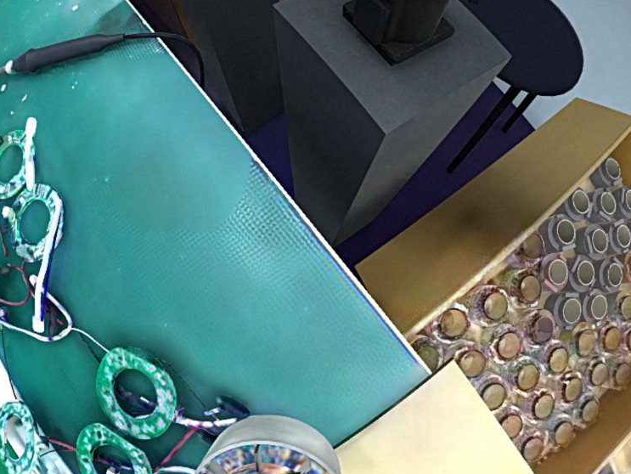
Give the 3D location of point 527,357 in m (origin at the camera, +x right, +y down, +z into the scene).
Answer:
(0.292, 0.166, 0.448)

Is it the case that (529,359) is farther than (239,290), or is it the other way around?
(529,359)

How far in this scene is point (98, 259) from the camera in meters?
0.223

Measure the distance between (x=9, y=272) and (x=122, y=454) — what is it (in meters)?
0.152

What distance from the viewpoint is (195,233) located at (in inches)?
8.96

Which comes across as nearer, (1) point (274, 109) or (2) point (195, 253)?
(2) point (195, 253)

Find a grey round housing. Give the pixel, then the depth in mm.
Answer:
[291, 465], 112 mm

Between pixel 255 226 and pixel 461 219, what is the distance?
308 millimetres

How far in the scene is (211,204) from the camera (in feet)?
0.757

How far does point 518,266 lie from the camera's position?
0.481 metres

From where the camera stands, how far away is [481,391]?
0.438 metres

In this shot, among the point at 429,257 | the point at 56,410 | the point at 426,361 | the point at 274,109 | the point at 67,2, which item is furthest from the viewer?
the point at 274,109

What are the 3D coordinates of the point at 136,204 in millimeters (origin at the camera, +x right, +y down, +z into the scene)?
(-118, -21, 230)

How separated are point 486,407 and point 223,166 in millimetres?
231

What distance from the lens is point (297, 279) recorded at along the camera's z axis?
225 millimetres

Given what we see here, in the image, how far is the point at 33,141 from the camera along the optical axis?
0.233 m

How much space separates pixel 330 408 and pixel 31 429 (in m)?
0.202

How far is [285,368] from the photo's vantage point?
0.217 metres
